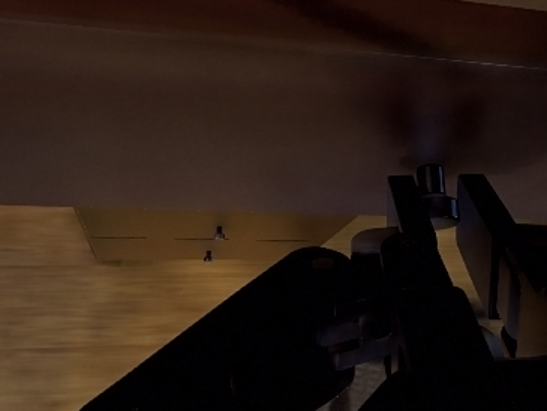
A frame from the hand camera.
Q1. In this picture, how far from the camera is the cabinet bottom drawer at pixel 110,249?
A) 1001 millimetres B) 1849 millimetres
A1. A

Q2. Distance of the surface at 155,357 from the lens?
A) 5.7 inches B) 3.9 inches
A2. B

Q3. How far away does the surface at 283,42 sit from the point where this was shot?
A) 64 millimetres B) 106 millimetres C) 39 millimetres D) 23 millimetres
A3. B

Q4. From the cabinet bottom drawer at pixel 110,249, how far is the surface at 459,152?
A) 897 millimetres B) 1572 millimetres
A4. A

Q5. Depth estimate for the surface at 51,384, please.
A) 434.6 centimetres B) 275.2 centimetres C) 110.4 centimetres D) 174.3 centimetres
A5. C

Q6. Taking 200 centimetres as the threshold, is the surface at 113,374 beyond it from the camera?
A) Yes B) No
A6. B

